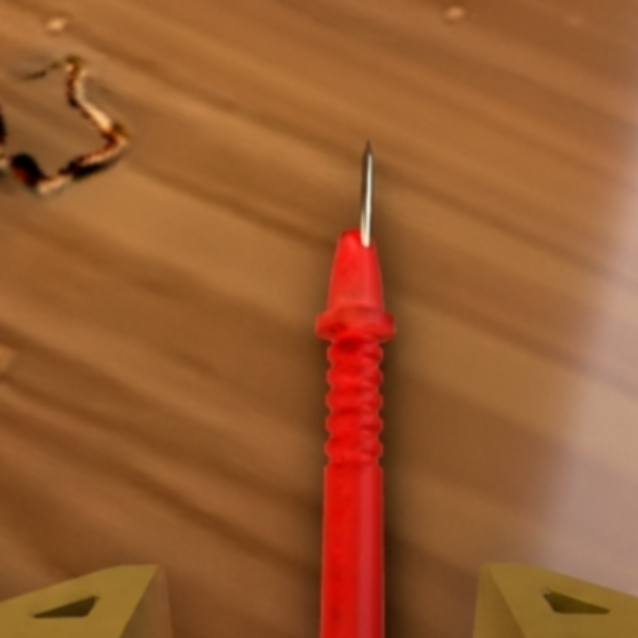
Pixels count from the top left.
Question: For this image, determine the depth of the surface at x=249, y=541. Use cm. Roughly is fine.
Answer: Approx. 11 cm

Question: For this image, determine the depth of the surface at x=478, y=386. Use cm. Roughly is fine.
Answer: Approx. 12 cm

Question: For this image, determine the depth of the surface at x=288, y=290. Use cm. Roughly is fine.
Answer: Approx. 12 cm

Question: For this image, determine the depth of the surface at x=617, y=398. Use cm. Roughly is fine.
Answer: Approx. 12 cm

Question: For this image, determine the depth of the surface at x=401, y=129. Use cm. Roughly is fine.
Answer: Approx. 13 cm

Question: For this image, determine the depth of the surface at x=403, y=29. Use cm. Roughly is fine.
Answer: Approx. 14 cm

